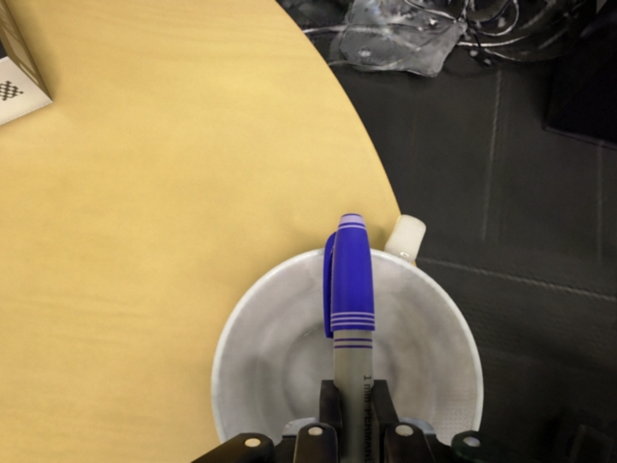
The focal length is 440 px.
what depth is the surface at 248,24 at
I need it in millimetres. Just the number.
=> 366
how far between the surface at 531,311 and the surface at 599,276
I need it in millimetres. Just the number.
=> 198
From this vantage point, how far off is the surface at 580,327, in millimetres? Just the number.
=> 983
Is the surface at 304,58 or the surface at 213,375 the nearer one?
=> surface at 213,375
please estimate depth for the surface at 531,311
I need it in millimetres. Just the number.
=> 997
